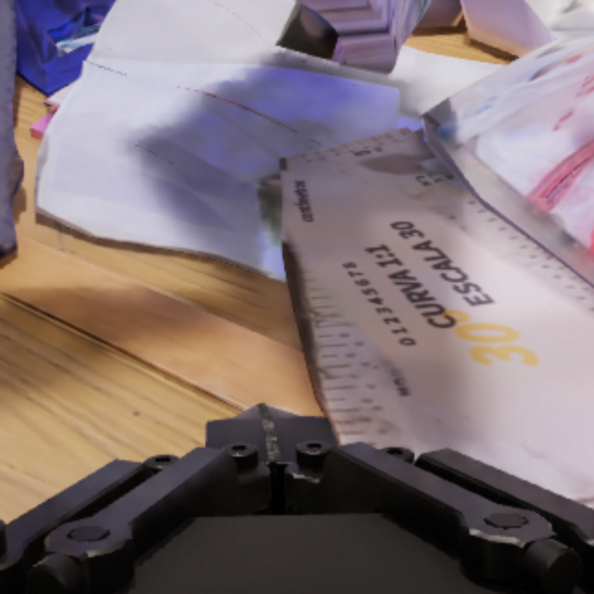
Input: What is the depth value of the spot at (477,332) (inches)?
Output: 20 in
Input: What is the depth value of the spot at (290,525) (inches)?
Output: 5 in
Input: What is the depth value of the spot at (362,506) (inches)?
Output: 6 in
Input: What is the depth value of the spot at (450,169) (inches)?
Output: 25 in
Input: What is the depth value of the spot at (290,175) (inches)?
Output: 25 in
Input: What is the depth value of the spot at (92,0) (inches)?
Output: 31 in
